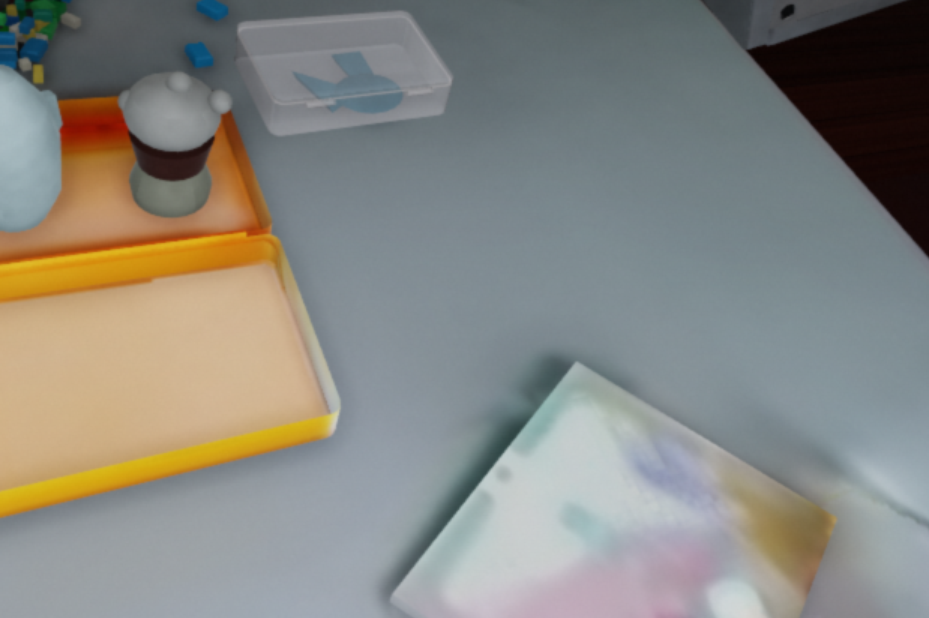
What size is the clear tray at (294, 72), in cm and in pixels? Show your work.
True size ≈ 10.1 cm
Opposite edges: (243, 81), (442, 58)
Apparent size = √((442 - 243)² + (81 - 58)²) = 200 px
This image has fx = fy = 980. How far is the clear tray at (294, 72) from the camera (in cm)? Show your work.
Distance from the camera = focal length · true size / apparent size = 980 · 10.1 / 200 = 49.5 cm
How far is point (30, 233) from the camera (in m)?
0.400
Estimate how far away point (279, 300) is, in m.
0.410
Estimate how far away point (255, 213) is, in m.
0.439
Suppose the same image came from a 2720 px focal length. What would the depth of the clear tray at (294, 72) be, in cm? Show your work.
Distance from the camera = focal length · true size / apparent size = 2720 · 10.1 / 200 = 137.4 cm
